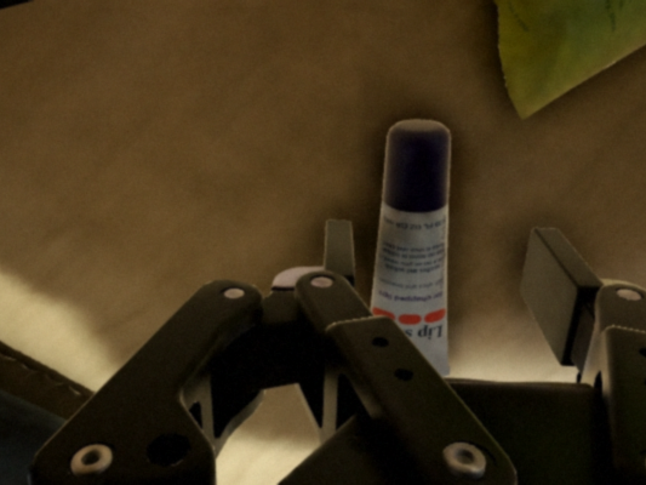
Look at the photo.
<question>Guess how far the surface at column 453, row 260 is from the lens. Give it in metres. Roughly is fine. Reply in plain English.</question>
<answer>Close to 0.18 metres.</answer>
<question>How far is the surface at column 188, row 351 located from the surface at column 319, row 290 in metres? Roughly is fine. Reply in plain English.</question>
<answer>Close to 0.03 metres.</answer>
<question>What distance separates the surface at column 172, row 441 from the camera in metres? Roughly is fine. Reply in plain English.</question>
<answer>I'd say 0.08 metres.</answer>
<question>Depth to the surface at column 319, row 290, please. Give it in metres. Roughly is fine. Reply in plain English.</question>
<answer>That's 0.12 metres.</answer>
<question>From where this photo was taken, how far away is the surface at column 525, row 81 in metres? Roughly is fine. Reply in plain English.</question>
<answer>Roughly 0.14 metres from the viewpoint.</answer>
<question>Roughly how far is the surface at column 525, row 81 from the surface at column 240, row 107 in the actual scene in metres? Roughly is fine. Reply in plain English.</question>
<answer>About 0.07 metres.</answer>
<question>What distance separates the surface at column 240, row 107 from the camera in metres? Roughly is fine. Reply in plain English.</question>
<answer>0.16 metres, roughly.</answer>
<question>Depth estimate for the surface at column 274, row 400, please. Give it in metres. Roughly is fine. Reply in plain English.</question>
<answer>0.20 metres or so.</answer>
